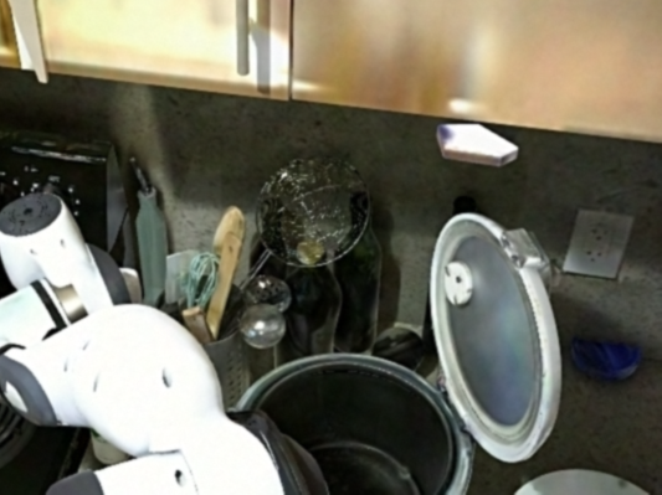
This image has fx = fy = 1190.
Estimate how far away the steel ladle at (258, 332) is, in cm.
150.2
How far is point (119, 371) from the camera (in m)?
0.88
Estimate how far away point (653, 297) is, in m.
1.60
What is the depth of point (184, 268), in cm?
151.9
